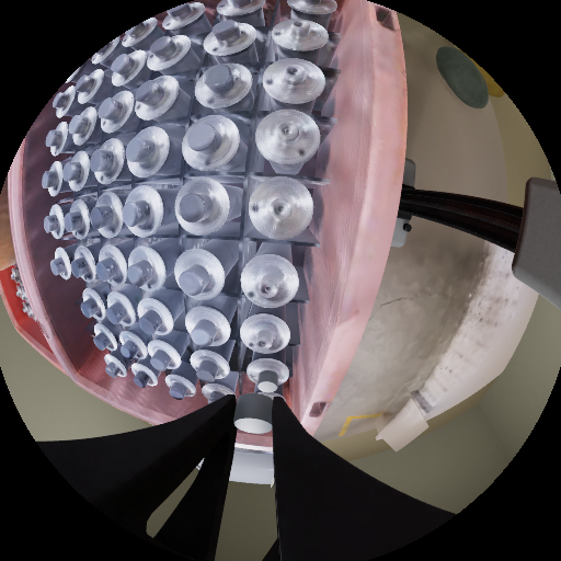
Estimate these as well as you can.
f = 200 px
**Checking: how far is point (122, 329) from the small grey cylinder seen at (255, 419)? In cm, please.**
18.1

**What's the extra depth of point (317, 72) beyond point (304, 460)? In cm, please.**
4.1

**Which of the small grey cylinder seen at (255, 419) or point (199, 216) is the shorter distance from the camera?**
small grey cylinder seen at (255, 419)

**Range to point (208, 195)? In cm, please.**
9.5

**closer to camera: point (122, 329) or point (274, 191)?**
point (274, 191)

**does point (321, 315) exceed 4.3 cm in distance from the camera
Reply YES or NO.**
YES

